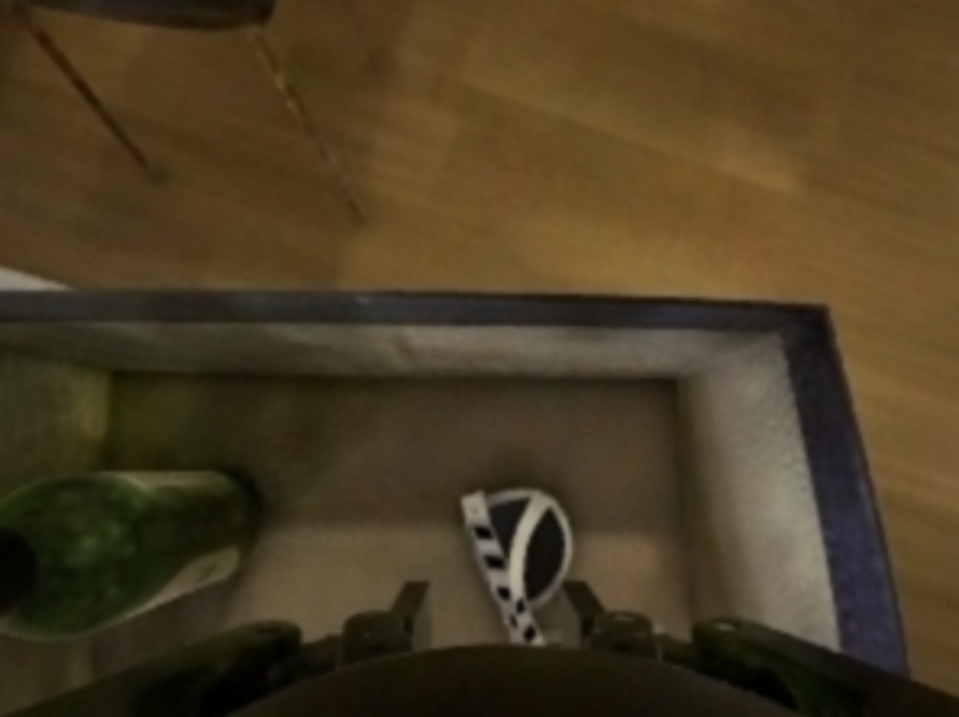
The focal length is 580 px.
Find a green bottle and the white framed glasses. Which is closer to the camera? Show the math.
Green bottle: pixel (72, 557), depth ≈ 15.4 cm
White framed glasses: pixel (505, 531), depth ≈ 25.4 cm
Comparison: 15.4 < 25.4
Answer: green bottle
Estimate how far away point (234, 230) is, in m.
1.047
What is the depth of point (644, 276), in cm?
103.8
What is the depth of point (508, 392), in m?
0.266
